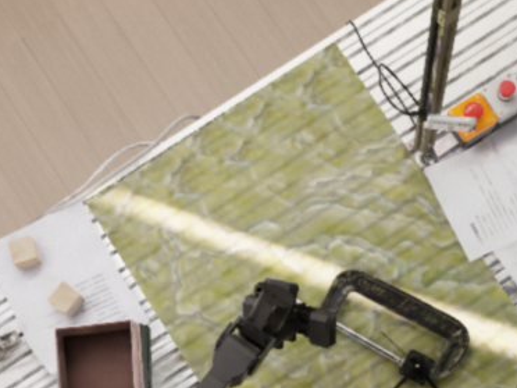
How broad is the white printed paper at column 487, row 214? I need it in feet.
Around 0.5 ft
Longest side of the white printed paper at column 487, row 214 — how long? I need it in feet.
Around 0.7 ft
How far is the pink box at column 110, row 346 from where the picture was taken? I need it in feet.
Around 7.9 ft
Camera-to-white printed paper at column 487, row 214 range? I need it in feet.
Around 8.3 ft
